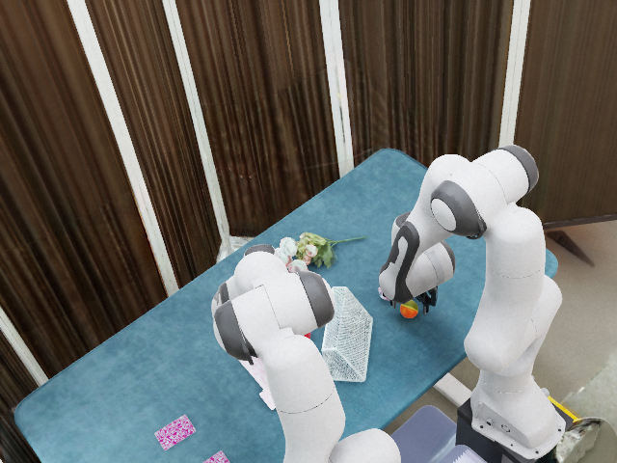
the pink flower bouquet at (308, 254) z distance from camera (m): 2.25
the spot at pixel (139, 340) observed depth (m): 2.18
the spot at pixel (443, 93) observed depth (m): 2.55
the spot at pixel (68, 94) z-depth (m): 1.91
camera-to-white mesh holder at (342, 294) distance (m): 2.10
point-to-point distance the pink flower bouquet at (308, 254)–the white mesh holder at (342, 294) (m): 0.20
greater camera distance (the spot at pixel (311, 343), the spot at pixel (610, 16)): spot at pixel (610, 16)
est. distance the spot at pixel (139, 340) to the spot at pixel (443, 93) (m): 1.19
